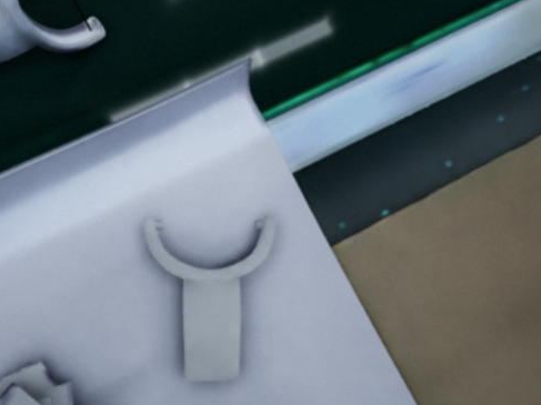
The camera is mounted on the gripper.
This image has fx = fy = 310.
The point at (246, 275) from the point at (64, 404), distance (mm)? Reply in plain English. A string stretched from the point at (246, 275) to the point at (64, 404) would measure 112 mm.
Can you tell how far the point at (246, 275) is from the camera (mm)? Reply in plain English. The point at (246, 275) lies at roughly 170 mm from the camera.
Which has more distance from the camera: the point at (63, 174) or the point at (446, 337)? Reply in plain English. Between the point at (63, 174) and the point at (446, 337), the one that lies farther from the camera is the point at (446, 337).
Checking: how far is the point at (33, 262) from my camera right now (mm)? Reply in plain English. The point at (33, 262) sits 138 mm from the camera.
